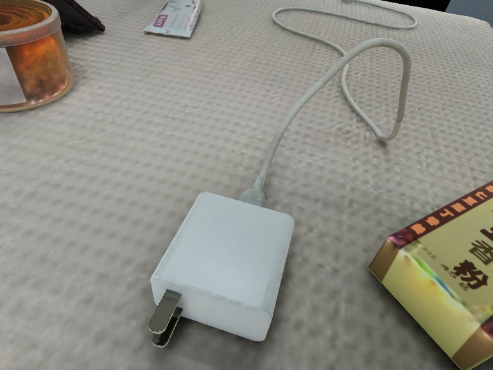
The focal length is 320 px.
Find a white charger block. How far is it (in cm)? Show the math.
Position in the image: (197, 277)
Edges: (159, 263), (278, 292)
Size in the image = √((278 − 159)² + (292 − 263)²) = 122 px
True size ≈ 4.8 cm
Depth = focal length × true size / size in the image = 320 × 4.8 / 122 = 12.6 cm
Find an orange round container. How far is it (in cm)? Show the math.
Position in the image: (20, 76)
Edges: (23, 43), (40, 105)
Size in the image = √((40 − 23)² + (105 − 43)²) = 64 px
True size ≈ 4.5 cm
Depth = focal length × true size / size in the image = 320 × 4.5 / 64 = 22.5 cm
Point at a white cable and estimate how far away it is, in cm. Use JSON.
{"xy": [273, 148], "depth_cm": 19.2}
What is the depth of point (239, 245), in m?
0.14
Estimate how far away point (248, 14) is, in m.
0.47
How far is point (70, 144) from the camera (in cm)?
21.8
